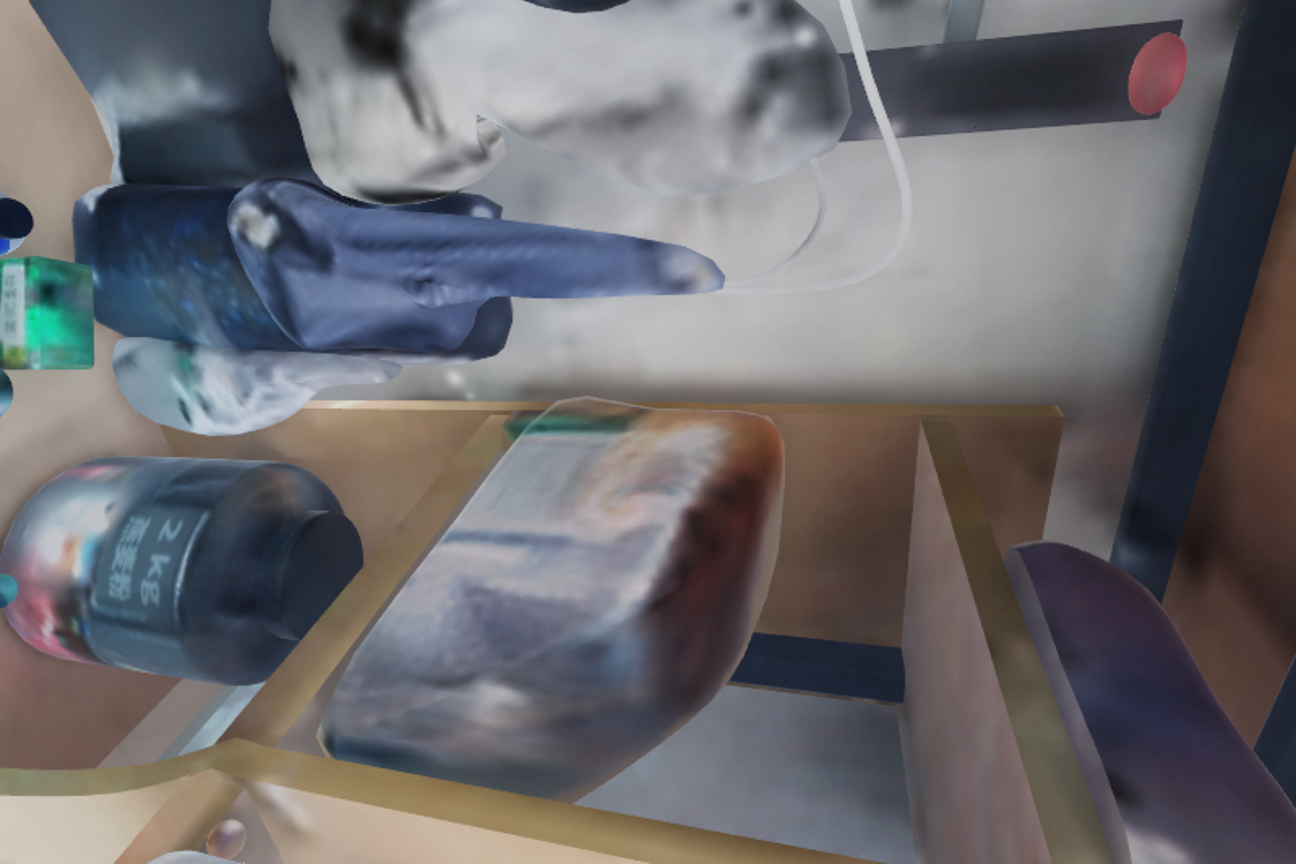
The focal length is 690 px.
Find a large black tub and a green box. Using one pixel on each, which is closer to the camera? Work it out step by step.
Large black tub: at (117, 538), depth ≈ 60.3 cm
Green box: at (18, 323), depth ≈ 54.0 cm
Compare the depths: 54.0 < 60.3
Closer to the camera: green box
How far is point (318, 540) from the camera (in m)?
0.642
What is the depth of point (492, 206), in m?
0.571
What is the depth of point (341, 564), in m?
0.673
